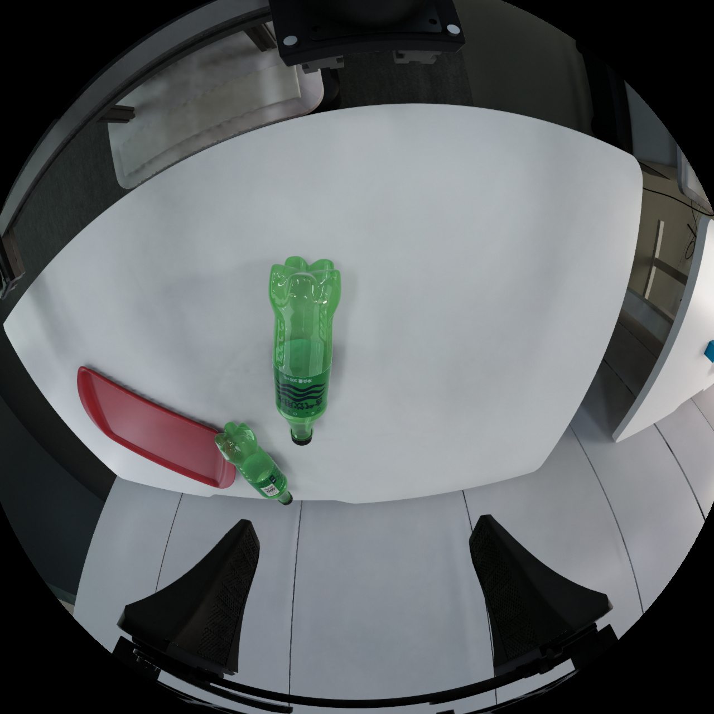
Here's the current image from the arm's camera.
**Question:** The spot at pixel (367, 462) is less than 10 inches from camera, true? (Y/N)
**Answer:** N

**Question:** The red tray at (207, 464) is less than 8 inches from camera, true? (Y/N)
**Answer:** N

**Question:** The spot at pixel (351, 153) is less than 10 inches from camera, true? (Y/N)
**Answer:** Y

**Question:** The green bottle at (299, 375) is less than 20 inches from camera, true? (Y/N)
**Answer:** Y

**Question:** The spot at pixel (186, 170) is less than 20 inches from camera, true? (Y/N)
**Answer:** Y

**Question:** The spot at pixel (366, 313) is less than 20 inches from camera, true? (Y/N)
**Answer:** Y

